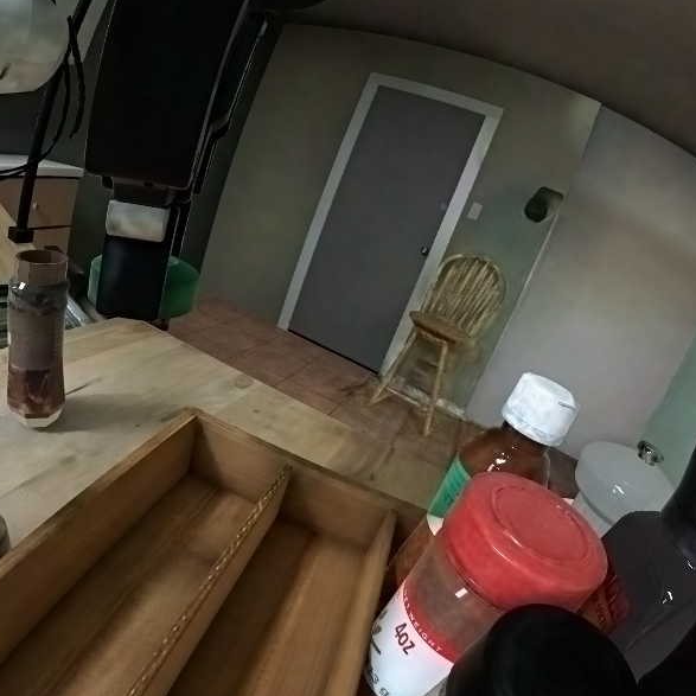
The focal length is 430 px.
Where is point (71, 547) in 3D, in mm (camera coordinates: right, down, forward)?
(-118, 81, 139)

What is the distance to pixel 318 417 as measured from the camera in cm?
38.8

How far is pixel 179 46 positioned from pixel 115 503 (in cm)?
18.3

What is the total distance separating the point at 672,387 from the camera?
29.2cm

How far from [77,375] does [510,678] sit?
36.0 centimetres

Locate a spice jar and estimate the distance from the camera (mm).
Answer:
(40, 387), 223 mm

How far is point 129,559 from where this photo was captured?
17.3cm

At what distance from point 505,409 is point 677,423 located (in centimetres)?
22.0

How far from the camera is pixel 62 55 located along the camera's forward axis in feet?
0.98

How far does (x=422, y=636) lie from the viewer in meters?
0.11

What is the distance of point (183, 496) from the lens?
0.23 metres

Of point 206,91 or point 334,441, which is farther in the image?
point 334,441

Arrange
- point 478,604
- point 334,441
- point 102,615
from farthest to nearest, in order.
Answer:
point 334,441 → point 102,615 → point 478,604

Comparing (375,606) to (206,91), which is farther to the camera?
(375,606)

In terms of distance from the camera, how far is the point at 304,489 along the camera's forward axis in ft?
0.76

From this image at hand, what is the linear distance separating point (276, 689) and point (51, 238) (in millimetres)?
1929

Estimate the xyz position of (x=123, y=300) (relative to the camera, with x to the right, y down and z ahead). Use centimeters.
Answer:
(-7.0, -1.6, 12.0)

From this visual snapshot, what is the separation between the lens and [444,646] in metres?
0.11
